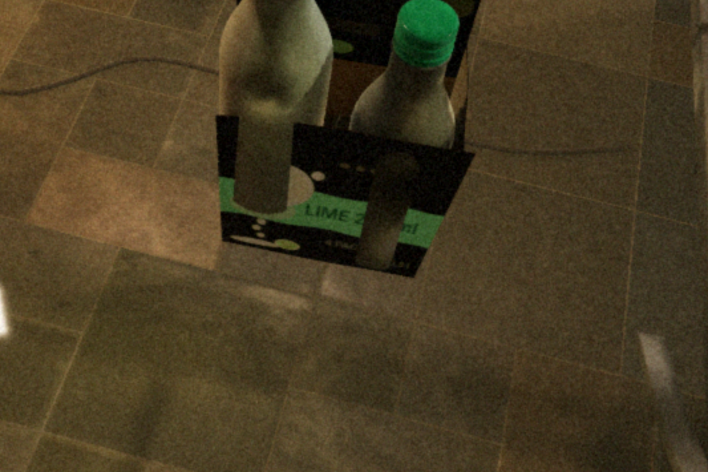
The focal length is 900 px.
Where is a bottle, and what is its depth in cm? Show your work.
Pixel: (279, 76)
Opposite edges: (219, 56), (333, 56)
Size in pixels = 333 - 219 = 114 px
True size ≈ 4.9 cm
Distance from the camera = focal length × true size / size in pixels = 900 × 4.9 / 114 = 38.7 cm
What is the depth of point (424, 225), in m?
0.450
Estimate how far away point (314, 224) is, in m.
0.465
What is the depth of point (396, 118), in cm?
39.6
